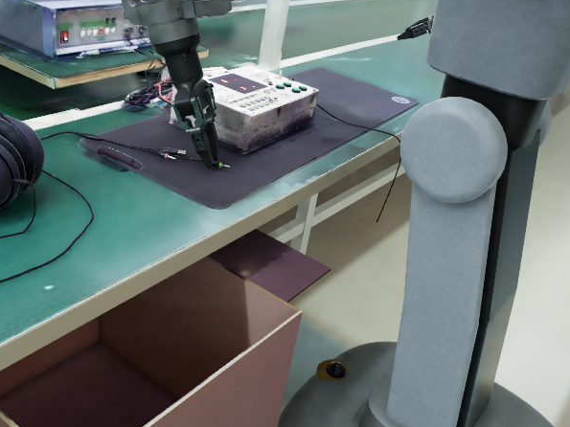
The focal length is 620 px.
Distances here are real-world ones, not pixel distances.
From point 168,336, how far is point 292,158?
1.211 ft

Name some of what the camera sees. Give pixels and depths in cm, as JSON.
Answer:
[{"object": "black headset cable", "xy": [168, 150], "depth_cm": 99.5}]

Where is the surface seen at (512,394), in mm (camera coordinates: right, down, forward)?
(478, 382, 1303)

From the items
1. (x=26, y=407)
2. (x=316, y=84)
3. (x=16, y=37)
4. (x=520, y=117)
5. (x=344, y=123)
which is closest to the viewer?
(x=520, y=117)

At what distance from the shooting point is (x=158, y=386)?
111.3cm

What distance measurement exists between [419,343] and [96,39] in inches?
31.31

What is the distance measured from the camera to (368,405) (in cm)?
110.5

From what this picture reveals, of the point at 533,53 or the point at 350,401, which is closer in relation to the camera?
the point at 533,53

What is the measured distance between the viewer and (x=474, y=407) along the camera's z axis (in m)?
1.04

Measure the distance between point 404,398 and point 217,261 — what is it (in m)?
0.40

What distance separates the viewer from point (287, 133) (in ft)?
3.81

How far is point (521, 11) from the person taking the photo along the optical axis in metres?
0.75

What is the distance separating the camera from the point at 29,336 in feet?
2.02

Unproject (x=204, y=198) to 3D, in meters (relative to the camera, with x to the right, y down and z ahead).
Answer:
(-0.116, -0.021, 0.893)

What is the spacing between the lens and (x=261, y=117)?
104.3cm

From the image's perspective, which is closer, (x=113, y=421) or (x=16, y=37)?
(x=113, y=421)

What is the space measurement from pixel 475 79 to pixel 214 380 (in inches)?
20.05

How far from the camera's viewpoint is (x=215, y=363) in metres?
0.99
